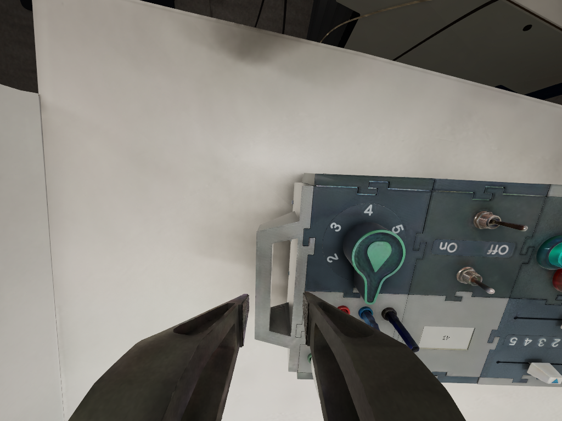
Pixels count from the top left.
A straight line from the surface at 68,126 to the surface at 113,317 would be 284 mm long.
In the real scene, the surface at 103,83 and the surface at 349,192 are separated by 307 mm, point to point.
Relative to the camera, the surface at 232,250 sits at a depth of 244 mm.
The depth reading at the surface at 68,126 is 208 mm.
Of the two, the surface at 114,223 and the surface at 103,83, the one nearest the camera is the surface at 103,83.
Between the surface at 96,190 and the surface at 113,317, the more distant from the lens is the surface at 113,317.
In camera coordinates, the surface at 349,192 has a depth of 140 mm.
